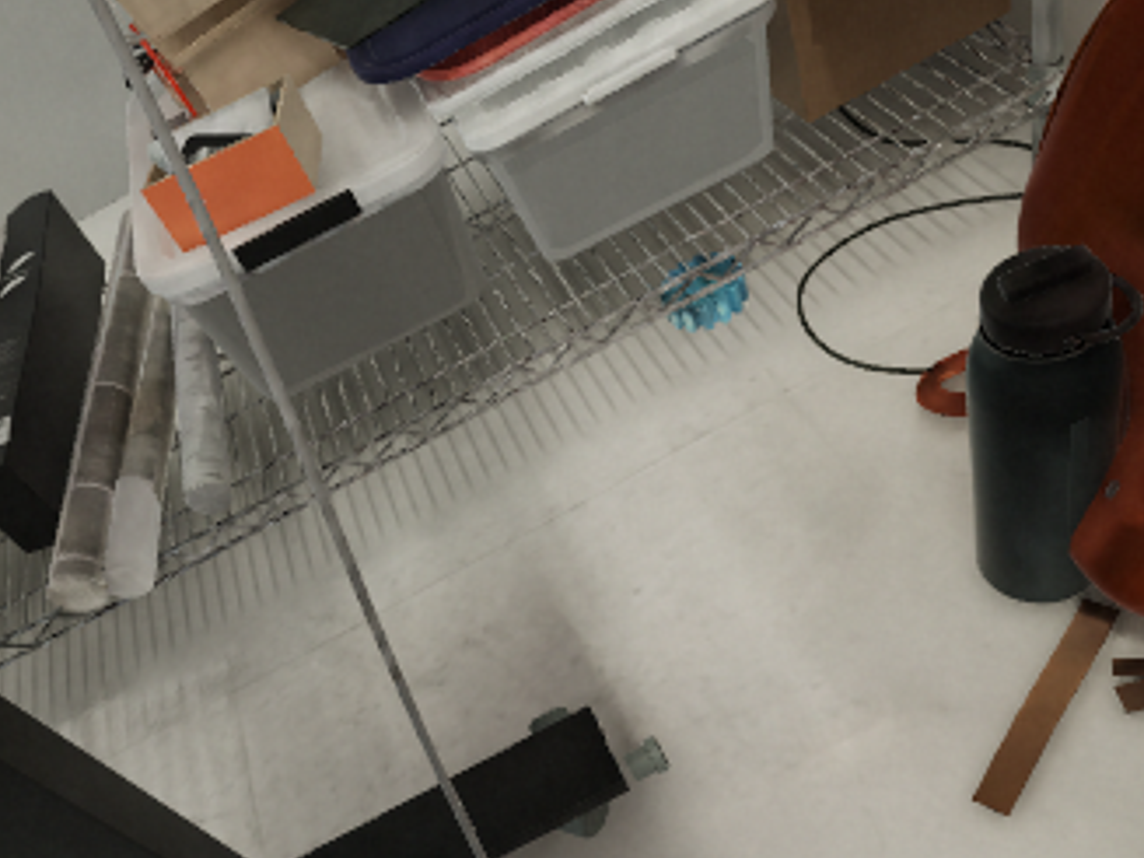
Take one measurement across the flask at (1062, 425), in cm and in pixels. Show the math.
Physical size: about 9.5 cm
Endpoints: (966, 407), (1119, 436)
Size in the image = sqrt((1119 - 966)^2 + (436 - 407)^2) = 156 px
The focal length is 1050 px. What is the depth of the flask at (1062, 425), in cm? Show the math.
Depth = focal length * physical size / size in the image = 1050 * 9.5 / 156 = 63.9 cm
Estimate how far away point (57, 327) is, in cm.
113.3
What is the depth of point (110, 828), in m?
0.60
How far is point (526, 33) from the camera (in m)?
0.88
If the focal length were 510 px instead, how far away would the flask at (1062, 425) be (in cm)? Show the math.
Depth = focal length * physical size / size in the image = 510 * 9.5 / 156 = 31.1 cm
